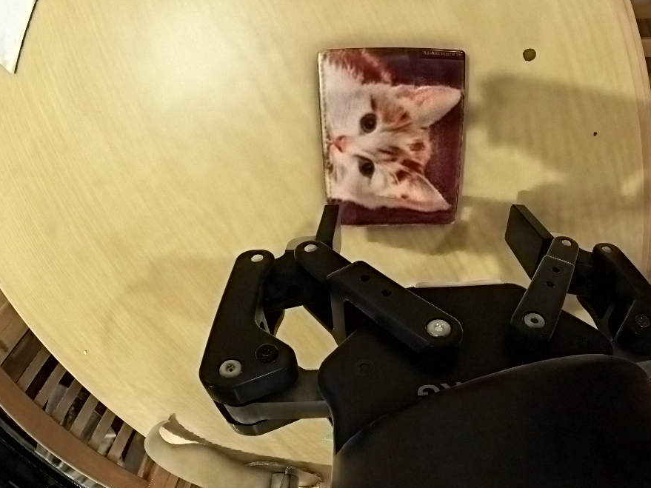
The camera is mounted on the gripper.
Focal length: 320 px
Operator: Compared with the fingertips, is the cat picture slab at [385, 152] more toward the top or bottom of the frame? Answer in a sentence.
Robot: The cat picture slab at [385, 152] is nearer the top of the frame than the fingertips.
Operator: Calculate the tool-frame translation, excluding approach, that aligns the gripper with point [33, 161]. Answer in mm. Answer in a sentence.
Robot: Aligning the claw with point [33, 161] in gripper coordinates takes 311 mm to the left and 44 mm up.
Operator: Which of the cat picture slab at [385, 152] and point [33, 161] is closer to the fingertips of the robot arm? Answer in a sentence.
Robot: Given the cat picture slab at [385, 152] and point [33, 161], the closer one to the gripper is the cat picture slab at [385, 152].
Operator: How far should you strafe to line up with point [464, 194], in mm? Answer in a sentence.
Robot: The left/right gap between the gripper fingers and point [464, 194] measures 28 mm to the right.
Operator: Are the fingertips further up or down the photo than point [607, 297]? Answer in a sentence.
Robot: In the photo, the fingertips appear further up.
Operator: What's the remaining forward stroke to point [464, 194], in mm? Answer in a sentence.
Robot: Only counting the approach direction, point [464, 194] is forward of the fingertip plane by 20 mm.
